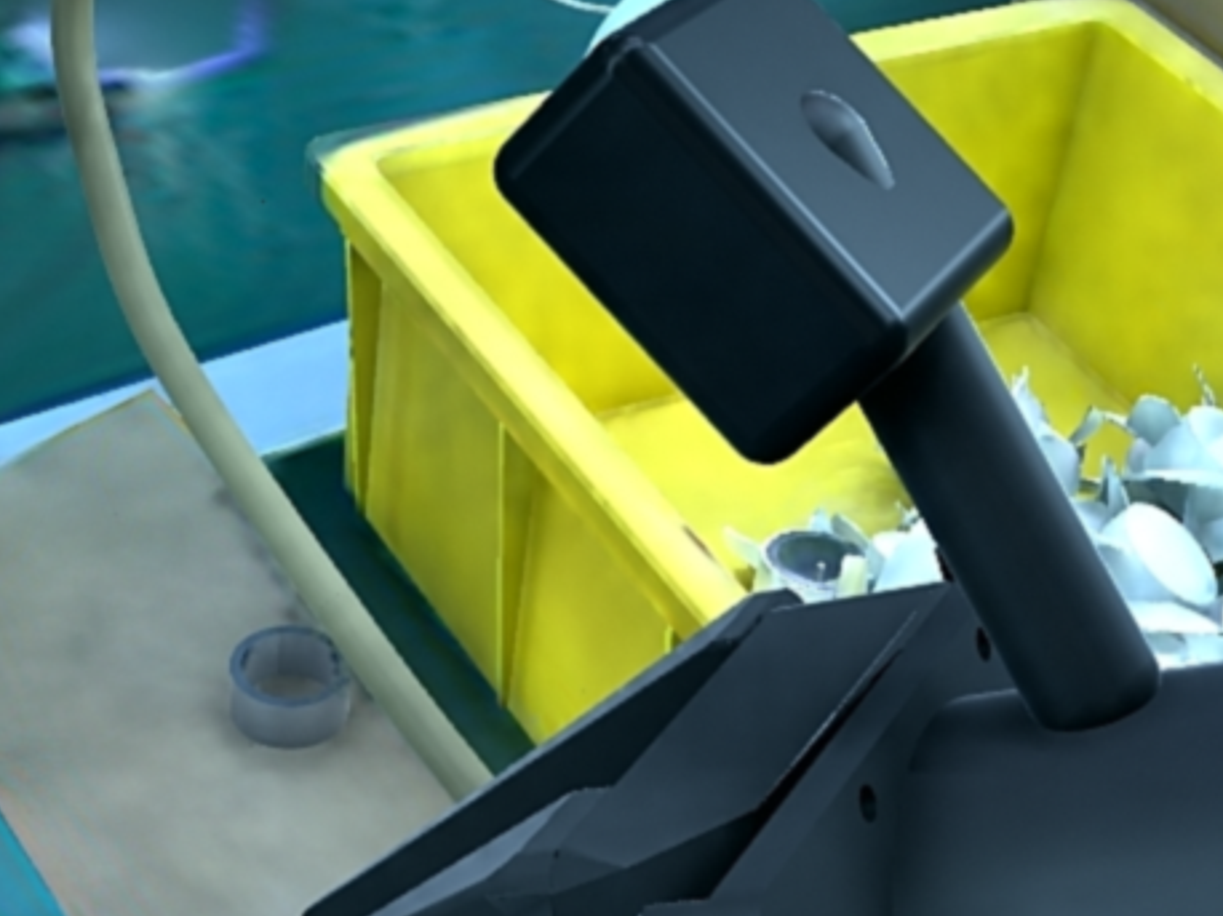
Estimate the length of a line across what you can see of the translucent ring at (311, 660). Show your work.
Actual span ≈ 2.3 cm
Opposite edges: (229, 687), (349, 687)
Span in the image = 349 - 229 = 120 px
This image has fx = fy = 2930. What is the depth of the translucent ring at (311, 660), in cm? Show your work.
Distance = focal length · actual span / span in the image = 2930 · 2.3 / 120 = 56.2 cm
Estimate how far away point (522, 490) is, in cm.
55.7
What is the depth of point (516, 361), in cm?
54.3
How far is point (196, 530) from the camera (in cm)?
61.8
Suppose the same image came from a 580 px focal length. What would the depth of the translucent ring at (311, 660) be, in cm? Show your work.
Distance = focal length · actual span / span in the image = 580 · 2.3 / 120 = 11.1 cm
